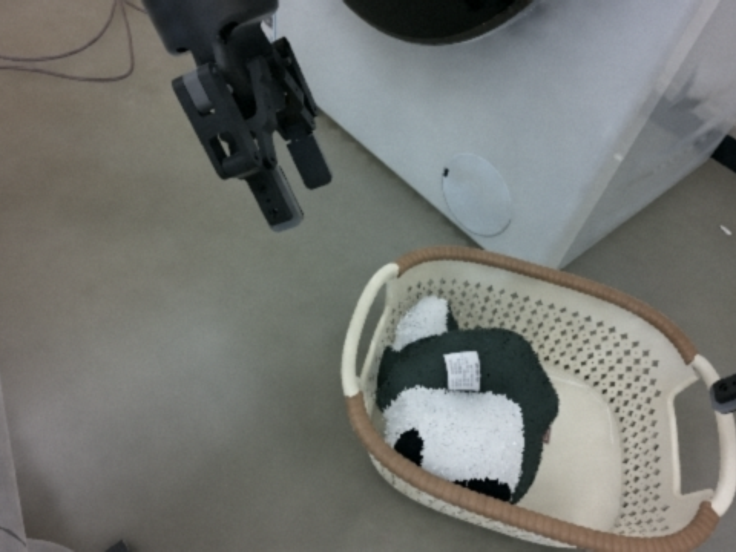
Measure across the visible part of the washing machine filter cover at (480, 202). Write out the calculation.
True size: about 9.9 cm
Opposite edges: (457, 155), (496, 234)
Apparent size = sqrt((496 - 457)^2 + (234 - 155)^2) = 88 px
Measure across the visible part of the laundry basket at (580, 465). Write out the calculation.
True size: about 23.1 cm
Opposite edges: (504, 533), (581, 277)
Apparent size = sqrt((581 - 504)^2 + (533 - 277)^2) = 267 px
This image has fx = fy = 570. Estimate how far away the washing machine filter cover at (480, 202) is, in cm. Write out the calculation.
Depth = focal length * true size / apparent size = 570 * 9.9 / 88 = 64.1 cm
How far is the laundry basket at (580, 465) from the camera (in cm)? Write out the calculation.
Depth = focal length * true size / apparent size = 570 * 23.1 / 267 = 49.3 cm
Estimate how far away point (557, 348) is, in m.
0.571
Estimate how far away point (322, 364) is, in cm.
57.0
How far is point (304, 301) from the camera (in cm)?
61.5
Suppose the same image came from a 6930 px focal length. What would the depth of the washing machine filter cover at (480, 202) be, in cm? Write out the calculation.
Depth = focal length * true size / apparent size = 6930 * 9.9 / 88 = 779.6 cm
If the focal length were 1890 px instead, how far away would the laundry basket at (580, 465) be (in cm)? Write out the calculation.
Depth = focal length * true size / apparent size = 1890 * 23.1 / 267 = 163.5 cm
